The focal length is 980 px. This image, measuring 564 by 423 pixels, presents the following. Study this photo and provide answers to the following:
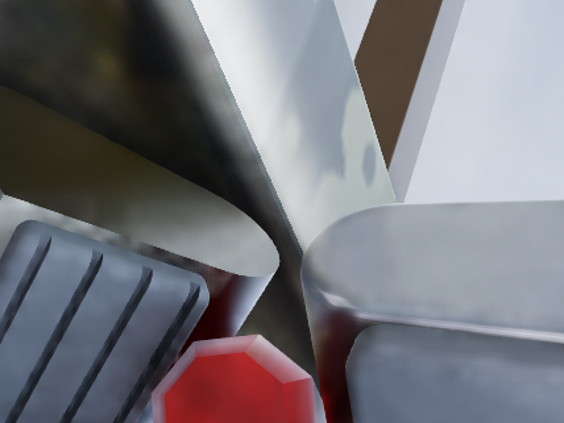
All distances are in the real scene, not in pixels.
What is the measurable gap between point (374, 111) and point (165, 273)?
1.540 feet

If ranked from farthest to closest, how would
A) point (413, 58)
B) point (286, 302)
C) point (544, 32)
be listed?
point (544, 32) > point (413, 58) > point (286, 302)

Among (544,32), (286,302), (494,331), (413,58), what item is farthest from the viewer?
(544,32)

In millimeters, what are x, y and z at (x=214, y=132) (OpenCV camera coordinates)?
(-6, -7, 80)

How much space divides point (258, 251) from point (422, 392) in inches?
0.75

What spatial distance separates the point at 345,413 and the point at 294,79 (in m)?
0.030

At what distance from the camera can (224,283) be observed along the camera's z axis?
0.238 feet

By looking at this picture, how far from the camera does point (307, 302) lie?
72 millimetres

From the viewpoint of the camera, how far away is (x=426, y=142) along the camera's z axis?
0.650 m

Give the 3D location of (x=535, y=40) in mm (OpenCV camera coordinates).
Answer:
(172, -117, 683)

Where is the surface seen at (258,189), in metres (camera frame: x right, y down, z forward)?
(-0.002, -0.002, 0.085)

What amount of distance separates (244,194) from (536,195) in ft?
1.771

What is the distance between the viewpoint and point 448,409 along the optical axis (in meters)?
0.065

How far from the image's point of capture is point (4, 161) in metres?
0.068

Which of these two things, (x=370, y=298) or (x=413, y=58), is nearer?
(x=370, y=298)

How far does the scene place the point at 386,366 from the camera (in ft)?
0.212

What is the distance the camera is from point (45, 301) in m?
0.066

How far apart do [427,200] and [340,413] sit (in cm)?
55.2

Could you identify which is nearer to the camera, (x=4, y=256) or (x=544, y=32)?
(x=4, y=256)

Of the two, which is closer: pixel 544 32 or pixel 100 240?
pixel 100 240

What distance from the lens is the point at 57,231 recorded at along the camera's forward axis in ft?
0.216

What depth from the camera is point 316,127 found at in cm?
9.3
